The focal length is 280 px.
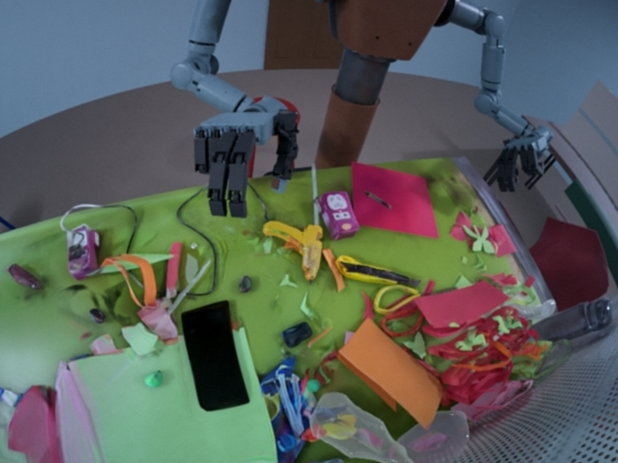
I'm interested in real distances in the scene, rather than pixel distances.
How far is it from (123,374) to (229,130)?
413 mm

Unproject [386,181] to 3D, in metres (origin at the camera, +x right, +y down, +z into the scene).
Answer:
(0.195, -0.125, 0.671)

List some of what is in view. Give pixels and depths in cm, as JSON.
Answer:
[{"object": "pale pink paper sheet", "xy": [70, 436], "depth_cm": 23.9}, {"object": "red paper rectangle", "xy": [458, 301], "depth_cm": 49.2}, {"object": "light green paper sheet", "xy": [139, 442], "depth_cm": 27.1}, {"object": "yellow glue gun", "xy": [291, 235], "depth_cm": 51.6}, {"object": "small black case", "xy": [289, 336], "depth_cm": 42.7}]

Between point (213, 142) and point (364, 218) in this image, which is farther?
point (364, 218)

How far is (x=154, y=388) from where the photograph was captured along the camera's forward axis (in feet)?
1.10

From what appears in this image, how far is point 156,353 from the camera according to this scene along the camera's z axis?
0.37 meters

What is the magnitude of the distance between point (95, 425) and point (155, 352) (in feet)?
0.56

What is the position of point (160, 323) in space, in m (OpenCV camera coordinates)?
(-0.244, 0.152, 0.397)

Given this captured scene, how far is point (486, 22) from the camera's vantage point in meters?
0.56

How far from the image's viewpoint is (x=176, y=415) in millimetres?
317

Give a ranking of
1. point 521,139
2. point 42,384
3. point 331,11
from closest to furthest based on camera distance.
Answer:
point 42,384, point 331,11, point 521,139

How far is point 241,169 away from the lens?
13.01 inches

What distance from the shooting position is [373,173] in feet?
2.22

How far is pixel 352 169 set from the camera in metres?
0.67

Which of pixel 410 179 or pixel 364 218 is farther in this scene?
pixel 410 179

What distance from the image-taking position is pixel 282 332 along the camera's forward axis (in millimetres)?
426

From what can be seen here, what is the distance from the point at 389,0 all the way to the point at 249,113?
0.42 meters

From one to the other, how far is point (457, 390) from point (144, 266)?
58.0 cm
